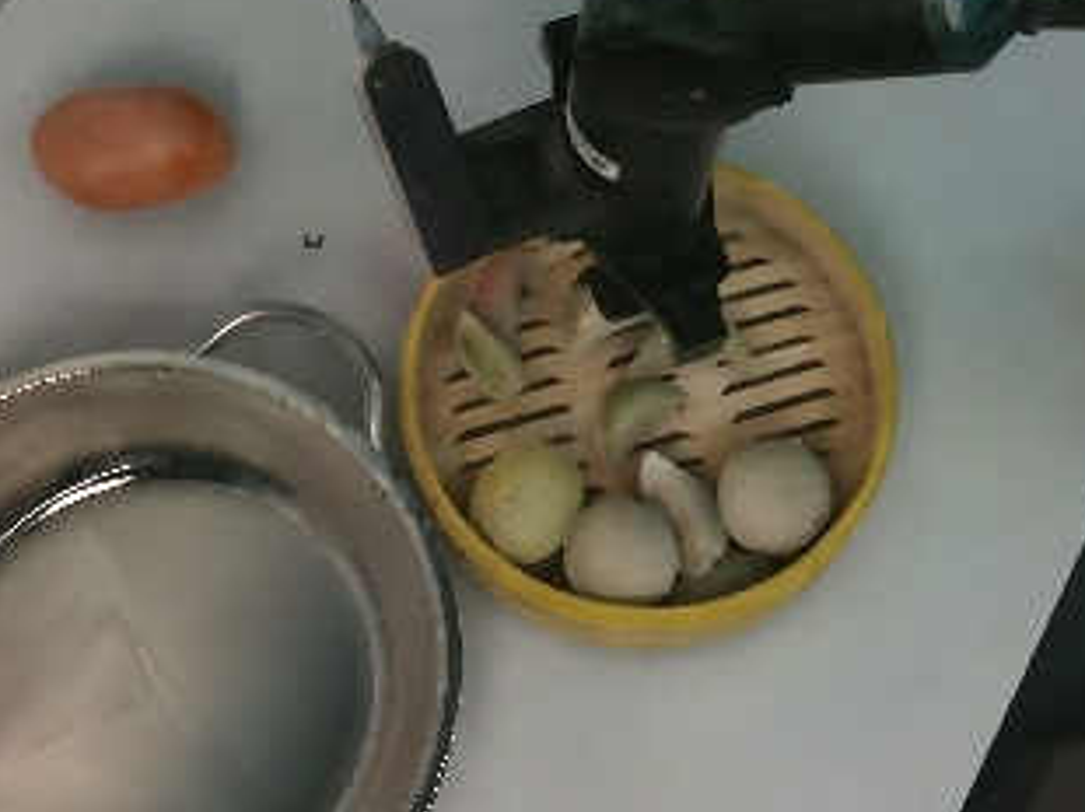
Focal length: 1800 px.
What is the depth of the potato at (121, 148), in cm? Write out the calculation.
True size: about 9.3 cm
Edge pixels: (31, 148), (238, 148)
Size in pixels = 238 - 31 = 207 px
Distance = focal length * true size / size in pixels = 1800 * 9.3 / 207 = 80.9 cm
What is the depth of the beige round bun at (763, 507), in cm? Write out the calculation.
True size: about 5.1 cm
Edge pixels: (733, 538), (815, 457)
Size in pixels = sqrt((815 - 733)^2 + (538 - 457)^2) = 115 px
Distance = focal length * true size / size in pixels = 1800 * 5.1 / 115 = 79.8 cm
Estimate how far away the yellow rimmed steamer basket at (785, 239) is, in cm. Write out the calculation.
True size: about 21.9 cm
Edge pixels: (430, 512), (888, 334)
Size in pixels = sqrt((888 - 430)^2 + (512 - 334)^2) = 491 px
Distance = focal length * true size / size in pixels = 1800 * 21.9 / 491 = 80.3 cm
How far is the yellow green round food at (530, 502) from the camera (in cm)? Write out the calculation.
True size: about 4.8 cm
Edge pixels: (490, 462), (566, 538)
Size in pixels = sqrt((566 - 490)^2 + (538 - 462)^2) = 107 px
Distance = focal length * true size / size in pixels = 1800 * 4.8 / 107 = 80.7 cm
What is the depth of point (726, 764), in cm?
80.1
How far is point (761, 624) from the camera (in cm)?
82.2
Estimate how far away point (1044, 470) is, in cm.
85.2
